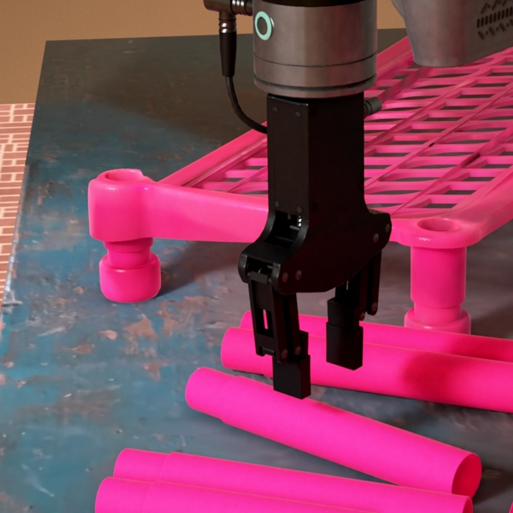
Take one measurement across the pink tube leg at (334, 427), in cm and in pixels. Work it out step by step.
Actual span ≈ 2.5 cm
Edge pixels: (324, 458), (341, 409)
Span in pixels = √((341 - 324)² + (458 - 409)²) = 52 px
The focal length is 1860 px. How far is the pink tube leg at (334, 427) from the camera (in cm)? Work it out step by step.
Distance from the camera = focal length · actual span / span in pixels = 1860 · 2.5 / 52 = 89.4 cm
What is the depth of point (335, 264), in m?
0.877
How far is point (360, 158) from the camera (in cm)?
87.4
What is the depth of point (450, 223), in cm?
102.1
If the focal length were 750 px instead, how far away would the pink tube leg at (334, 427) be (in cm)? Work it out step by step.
Distance from the camera = focal length · actual span / span in pixels = 750 · 2.5 / 52 = 36.1 cm
